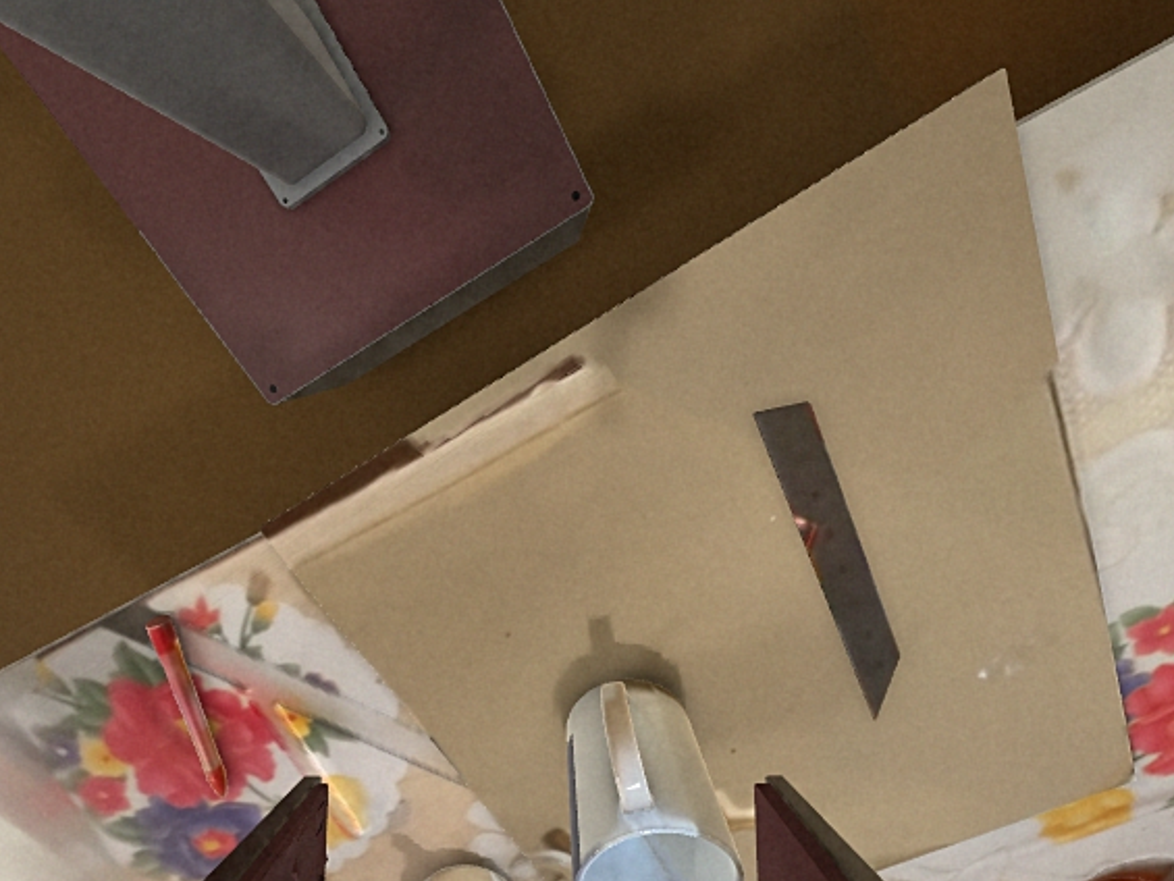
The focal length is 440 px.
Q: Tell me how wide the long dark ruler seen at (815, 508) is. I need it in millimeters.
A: About 30mm.
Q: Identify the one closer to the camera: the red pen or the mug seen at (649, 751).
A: Closer: the mug
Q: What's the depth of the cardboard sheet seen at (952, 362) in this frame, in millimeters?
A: Maybe 228mm.
